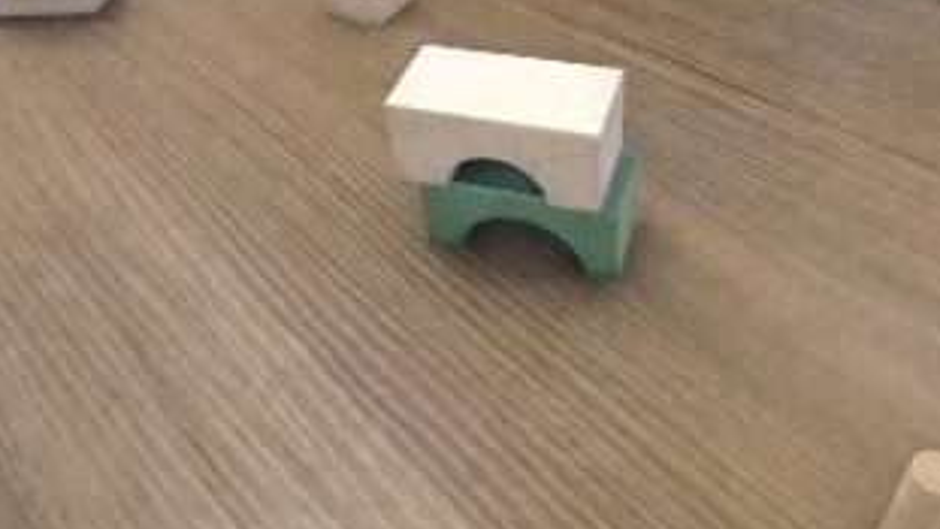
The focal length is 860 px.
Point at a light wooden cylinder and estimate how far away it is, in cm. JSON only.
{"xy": [932, 470], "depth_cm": 15.5}
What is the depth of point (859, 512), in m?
0.200
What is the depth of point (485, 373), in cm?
23.8
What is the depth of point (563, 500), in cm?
20.8
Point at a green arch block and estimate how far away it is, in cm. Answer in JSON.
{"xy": [615, 222], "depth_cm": 24.0}
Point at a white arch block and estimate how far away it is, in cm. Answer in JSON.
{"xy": [436, 101], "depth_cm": 23.5}
